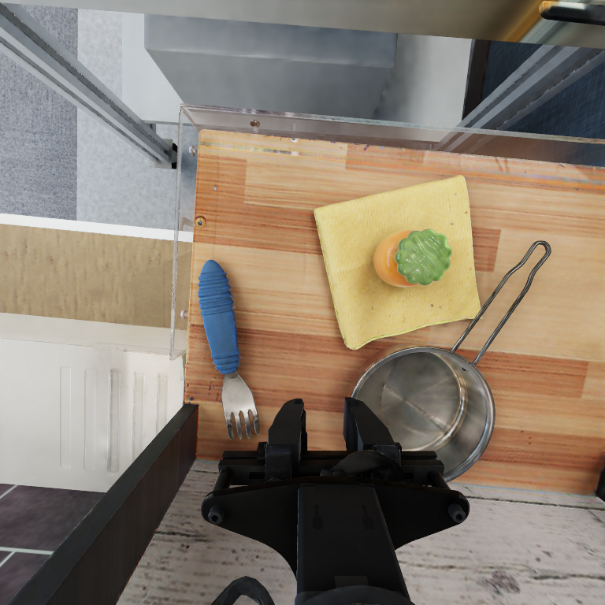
Q: How far does the camera sit from the spot at pixel 466,588? Use a full sentence.
A: Seen from the camera, the spot at pixel 466,588 lies at a depth of 0.148 m.
Q: How far does the camera sit from the silver metal pan seen at 458,409? Use a full sentence.
A: Seen from the camera, the silver metal pan seen at 458,409 lies at a depth of 0.218 m.
Q: How far does the camera sit from the fork seen at 225,343? Use a full sentence.
A: Seen from the camera, the fork seen at 225,343 lies at a depth of 0.198 m.
Q: How far does the camera sit from the spot at pixel 589,398? Use a full sentence.
A: Seen from the camera, the spot at pixel 589,398 lies at a depth of 0.218 m.
Q: How far does the camera sit from the spot at pixel 425,5? Use a full sentence.
A: Seen from the camera, the spot at pixel 425,5 lies at a depth of 0.203 m.
